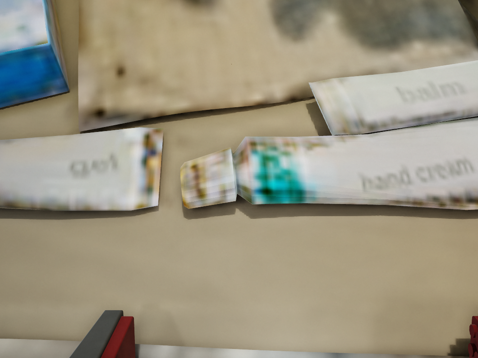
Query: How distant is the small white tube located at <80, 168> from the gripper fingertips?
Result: Measured at the fingertips, my distance to the small white tube located at <80, 168> is 8.4 cm.
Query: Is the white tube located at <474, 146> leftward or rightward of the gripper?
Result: Horizontally, the white tube located at <474, 146> is offset from the gripper to the right.
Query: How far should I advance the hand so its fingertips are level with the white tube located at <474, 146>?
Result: The white tube located at <474, 146> lies ahead of the gripper tips, along the gripper axis, by 3.3 cm.
